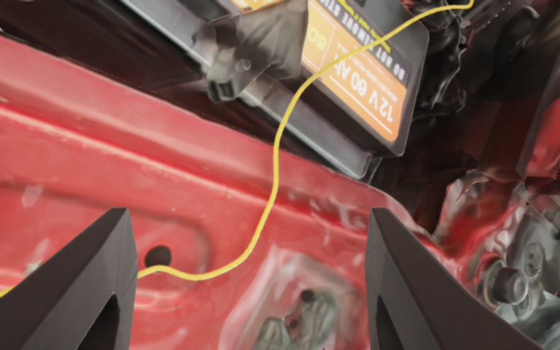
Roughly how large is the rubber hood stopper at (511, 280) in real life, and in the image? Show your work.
Actual span ≈ 2.1 cm
Endpoints: (507, 303), (514, 268)
Apparent span = √((514 − 507)² + (303 − 268)²) = 36 px
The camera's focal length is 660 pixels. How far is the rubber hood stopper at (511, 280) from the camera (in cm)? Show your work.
Depth = focal length × actual span ÷ apparent span = 660 × 2.1 ÷ 36 = 38.5 cm
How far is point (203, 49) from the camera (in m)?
0.32
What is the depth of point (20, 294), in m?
0.08
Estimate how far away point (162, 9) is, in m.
0.31
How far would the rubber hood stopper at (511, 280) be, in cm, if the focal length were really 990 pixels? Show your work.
Depth = focal length × actual span ÷ apparent span = 990 × 2.1 ÷ 36 = 57.8 cm
